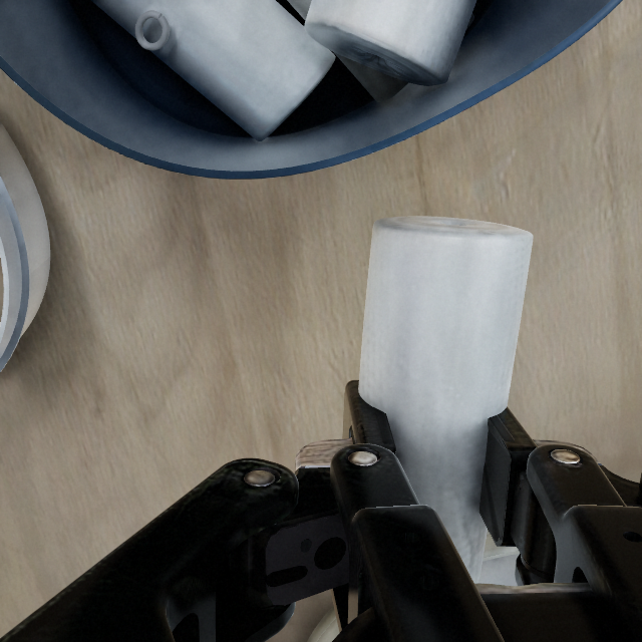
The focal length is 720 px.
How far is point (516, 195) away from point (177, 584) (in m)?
0.17

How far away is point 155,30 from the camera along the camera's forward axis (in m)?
0.17

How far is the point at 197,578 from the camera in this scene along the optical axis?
0.320ft

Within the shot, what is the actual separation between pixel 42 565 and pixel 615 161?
23.2 centimetres

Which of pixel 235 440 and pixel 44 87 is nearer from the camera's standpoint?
pixel 44 87

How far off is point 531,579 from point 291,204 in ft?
0.43

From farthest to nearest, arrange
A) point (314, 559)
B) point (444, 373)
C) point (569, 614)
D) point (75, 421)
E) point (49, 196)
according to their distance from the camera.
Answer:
point (75, 421) > point (49, 196) > point (444, 373) > point (314, 559) > point (569, 614)

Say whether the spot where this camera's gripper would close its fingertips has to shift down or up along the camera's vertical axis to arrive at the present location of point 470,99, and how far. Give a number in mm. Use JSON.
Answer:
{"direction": "up", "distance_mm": 60}

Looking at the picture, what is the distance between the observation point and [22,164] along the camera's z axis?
0.676 feet

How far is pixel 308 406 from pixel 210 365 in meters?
0.04

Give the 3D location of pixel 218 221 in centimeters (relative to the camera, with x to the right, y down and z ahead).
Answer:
(-3.1, -3.0, 21.9)

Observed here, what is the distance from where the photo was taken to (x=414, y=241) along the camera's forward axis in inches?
5.45

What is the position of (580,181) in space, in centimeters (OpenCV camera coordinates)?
(8.1, -4.3, 22.3)

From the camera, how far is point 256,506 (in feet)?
0.36

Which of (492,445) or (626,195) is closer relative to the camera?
(492,445)

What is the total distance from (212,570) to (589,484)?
6.2cm

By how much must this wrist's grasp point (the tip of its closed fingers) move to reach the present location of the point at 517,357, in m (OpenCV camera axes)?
(0.042, -0.011, 0.067)

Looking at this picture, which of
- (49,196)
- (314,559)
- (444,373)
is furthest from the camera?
(49,196)

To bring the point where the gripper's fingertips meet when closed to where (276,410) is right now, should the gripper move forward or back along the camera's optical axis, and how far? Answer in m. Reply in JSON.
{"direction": "forward", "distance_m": 0.067}

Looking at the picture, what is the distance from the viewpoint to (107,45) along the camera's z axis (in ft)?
0.65

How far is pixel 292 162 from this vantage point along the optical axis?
12.9cm

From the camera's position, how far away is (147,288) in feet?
0.73

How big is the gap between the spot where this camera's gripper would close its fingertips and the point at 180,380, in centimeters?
9.2

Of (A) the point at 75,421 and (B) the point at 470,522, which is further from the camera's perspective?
(A) the point at 75,421

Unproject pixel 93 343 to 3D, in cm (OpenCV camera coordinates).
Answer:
(-7.2, 0.7, 22.7)

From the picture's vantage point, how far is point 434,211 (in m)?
0.22

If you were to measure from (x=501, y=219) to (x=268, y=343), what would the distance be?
0.08m
